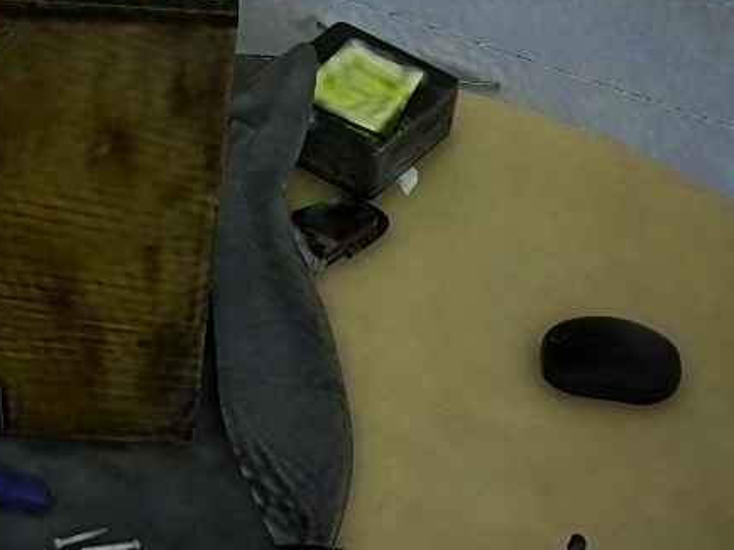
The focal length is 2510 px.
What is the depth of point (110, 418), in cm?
160.9
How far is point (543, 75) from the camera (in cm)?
253.1
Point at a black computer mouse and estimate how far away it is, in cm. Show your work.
Position in the image: (604, 346)
Edges: (539, 348), (681, 368)
Size in pixels = √((681 - 539)² + (368 - 348)²) = 143 px
Real size ≈ 9.4 cm
Depth = focal length × real size / size in pixels = 2510 × 9.4 / 143 = 165.0 cm
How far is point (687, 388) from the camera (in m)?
1.685
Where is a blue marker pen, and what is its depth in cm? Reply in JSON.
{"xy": [29, 498], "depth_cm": 156.4}
